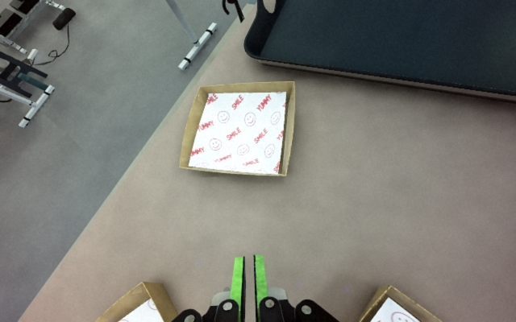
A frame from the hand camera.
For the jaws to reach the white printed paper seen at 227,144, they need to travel 3.2 cm left, 9.7 cm up and 13.8 cm forward.
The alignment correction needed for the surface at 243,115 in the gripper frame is 0.8 cm left and 14.1 cm up.
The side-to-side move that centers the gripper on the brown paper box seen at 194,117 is 8.0 cm left.
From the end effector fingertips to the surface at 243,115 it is 20.3 cm.
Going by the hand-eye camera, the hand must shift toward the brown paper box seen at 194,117 up.
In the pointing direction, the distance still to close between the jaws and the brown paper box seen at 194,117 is 14.2 cm.
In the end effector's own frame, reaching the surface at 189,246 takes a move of 8.0 cm left, 3.8 cm down and 9.9 cm forward.
